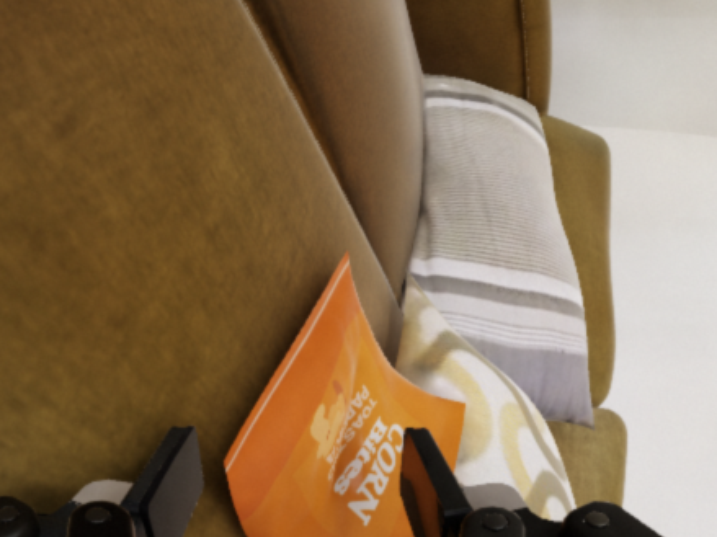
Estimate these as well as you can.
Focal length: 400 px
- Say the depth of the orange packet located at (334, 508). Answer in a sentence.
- I'd say 16.0 cm.
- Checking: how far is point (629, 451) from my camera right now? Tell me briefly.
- About 74.5 cm.
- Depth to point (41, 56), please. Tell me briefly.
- 6.4 cm or so.
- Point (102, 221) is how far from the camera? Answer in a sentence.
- That's 8.3 cm.
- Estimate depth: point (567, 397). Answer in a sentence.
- It's roughly 48.6 cm from the lens.
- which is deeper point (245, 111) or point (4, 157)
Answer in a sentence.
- Point (245, 111) is more distant.
